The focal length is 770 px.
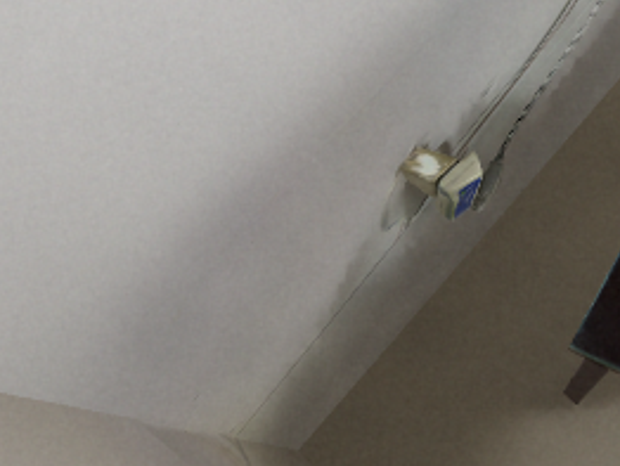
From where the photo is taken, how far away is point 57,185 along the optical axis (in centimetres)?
42.2

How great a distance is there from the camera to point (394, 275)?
97.5cm

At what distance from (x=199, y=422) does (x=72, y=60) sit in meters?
0.500

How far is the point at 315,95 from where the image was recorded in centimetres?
54.3

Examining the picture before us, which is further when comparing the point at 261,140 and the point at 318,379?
the point at 318,379

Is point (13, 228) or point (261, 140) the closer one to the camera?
point (13, 228)

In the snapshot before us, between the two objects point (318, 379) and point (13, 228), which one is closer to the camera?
point (13, 228)

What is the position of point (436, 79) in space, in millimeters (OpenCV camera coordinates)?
(113, -138, 674)

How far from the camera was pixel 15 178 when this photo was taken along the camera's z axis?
398 millimetres

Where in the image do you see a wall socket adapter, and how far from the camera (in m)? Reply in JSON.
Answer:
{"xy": [457, 185], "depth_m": 0.712}

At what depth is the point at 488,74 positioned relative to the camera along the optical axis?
2.498 ft

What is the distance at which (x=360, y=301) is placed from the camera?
94.0 cm

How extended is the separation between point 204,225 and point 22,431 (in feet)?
0.518

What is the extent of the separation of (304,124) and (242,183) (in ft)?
0.195

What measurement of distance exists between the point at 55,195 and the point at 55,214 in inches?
0.55

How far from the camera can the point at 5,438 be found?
0.469 metres

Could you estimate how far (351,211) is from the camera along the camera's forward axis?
731mm

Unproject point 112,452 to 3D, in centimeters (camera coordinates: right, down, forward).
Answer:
(-12.6, 14.6, 57.7)
